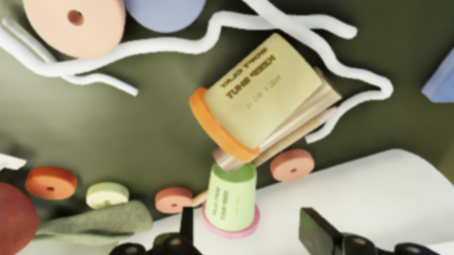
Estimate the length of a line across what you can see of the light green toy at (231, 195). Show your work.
Physical span ≈ 3.7 cm
Edge pixels: (207, 194), (254, 197)
Span in pixels = sqrt((254 - 207)^2 + (197 - 194)^2) = 47 px
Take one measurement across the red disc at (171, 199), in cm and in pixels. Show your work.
Physical span ≈ 3.6 cm
Edge pixels: (155, 199), (192, 199)
Span in pixels = 192 - 155 = 37 px
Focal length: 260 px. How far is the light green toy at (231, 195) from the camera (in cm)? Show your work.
Depth = focal length * physical span / span in pixels = 260 * 3.7 / 47 = 20.5 cm
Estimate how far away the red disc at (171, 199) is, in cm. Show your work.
Depth = focal length * physical span / span in pixels = 260 * 3.6 / 37 = 25.3 cm
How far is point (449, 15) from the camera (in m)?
0.142
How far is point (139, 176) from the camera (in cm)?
22.8
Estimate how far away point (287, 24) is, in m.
0.118
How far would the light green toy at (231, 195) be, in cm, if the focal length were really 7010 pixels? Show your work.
Depth = focal length * physical span / span in pixels = 7010 * 3.7 / 47 = 551.9 cm
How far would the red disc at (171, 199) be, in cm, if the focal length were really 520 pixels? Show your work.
Depth = focal length * physical span / span in pixels = 520 * 3.6 / 37 = 50.6 cm
